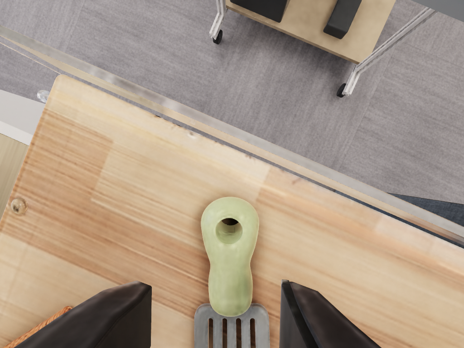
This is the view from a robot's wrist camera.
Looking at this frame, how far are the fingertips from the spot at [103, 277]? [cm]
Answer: 6.3
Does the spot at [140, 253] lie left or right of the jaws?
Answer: left
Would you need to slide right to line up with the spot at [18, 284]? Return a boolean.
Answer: False
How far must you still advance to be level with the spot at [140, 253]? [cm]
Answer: 3.1
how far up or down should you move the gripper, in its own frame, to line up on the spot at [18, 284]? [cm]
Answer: 1.1 down
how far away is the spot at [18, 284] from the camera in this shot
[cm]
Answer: 9.5
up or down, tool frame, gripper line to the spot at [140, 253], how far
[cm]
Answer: 0.4 up
